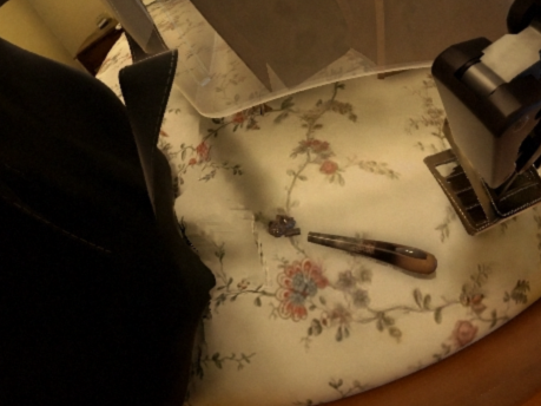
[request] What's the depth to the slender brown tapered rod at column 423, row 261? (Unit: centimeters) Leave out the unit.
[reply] 15.0
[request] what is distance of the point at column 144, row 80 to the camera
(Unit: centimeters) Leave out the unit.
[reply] 11.1
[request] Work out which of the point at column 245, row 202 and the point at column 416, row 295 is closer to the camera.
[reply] point at column 416, row 295
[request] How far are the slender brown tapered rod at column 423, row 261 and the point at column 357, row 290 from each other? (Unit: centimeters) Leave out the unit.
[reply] 4.8
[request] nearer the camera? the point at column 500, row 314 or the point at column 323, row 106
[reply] point at column 500, row 314
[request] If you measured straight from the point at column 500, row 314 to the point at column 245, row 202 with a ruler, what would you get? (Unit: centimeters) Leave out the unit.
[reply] 21.2
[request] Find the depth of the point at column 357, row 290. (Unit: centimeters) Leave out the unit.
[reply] 16.9
